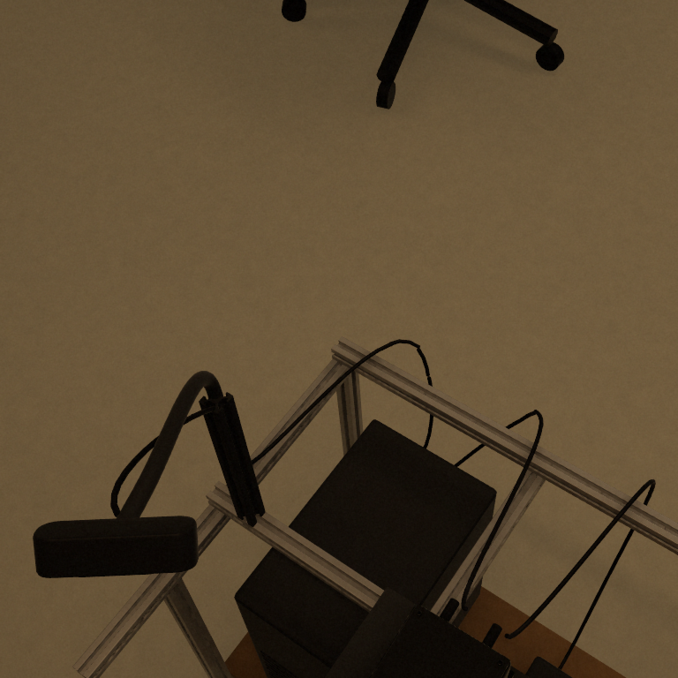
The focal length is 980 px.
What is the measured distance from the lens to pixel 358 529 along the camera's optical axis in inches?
39.77

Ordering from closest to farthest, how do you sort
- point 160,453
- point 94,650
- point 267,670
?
point 160,453
point 94,650
point 267,670

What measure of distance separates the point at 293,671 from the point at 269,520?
0.729ft

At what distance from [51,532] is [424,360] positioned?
0.582 metres

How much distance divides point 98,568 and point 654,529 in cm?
57.3

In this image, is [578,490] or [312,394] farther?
[312,394]

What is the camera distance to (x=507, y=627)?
124.5cm

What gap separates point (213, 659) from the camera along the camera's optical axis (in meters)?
1.160

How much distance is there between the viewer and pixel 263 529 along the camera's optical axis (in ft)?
3.079

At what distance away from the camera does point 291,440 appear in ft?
3.381

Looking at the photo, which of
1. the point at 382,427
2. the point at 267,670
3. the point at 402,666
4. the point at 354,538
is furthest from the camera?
the point at 267,670

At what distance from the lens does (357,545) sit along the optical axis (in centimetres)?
100.0

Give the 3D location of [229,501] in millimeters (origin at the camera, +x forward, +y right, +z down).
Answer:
(964, -107, 160)

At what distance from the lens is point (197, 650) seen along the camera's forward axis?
3.699 feet

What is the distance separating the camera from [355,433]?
118.9cm

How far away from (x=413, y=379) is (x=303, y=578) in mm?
233

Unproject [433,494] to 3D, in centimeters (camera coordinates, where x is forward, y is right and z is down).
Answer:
(102.7, 9.9, 16.4)

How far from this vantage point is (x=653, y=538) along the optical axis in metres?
0.924

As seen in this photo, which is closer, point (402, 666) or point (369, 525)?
point (402, 666)

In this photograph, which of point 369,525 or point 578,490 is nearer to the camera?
point 578,490

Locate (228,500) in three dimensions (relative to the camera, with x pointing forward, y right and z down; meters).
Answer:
(0.964, -0.109, 0.160)

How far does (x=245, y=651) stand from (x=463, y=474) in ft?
1.355

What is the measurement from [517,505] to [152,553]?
0.508 metres
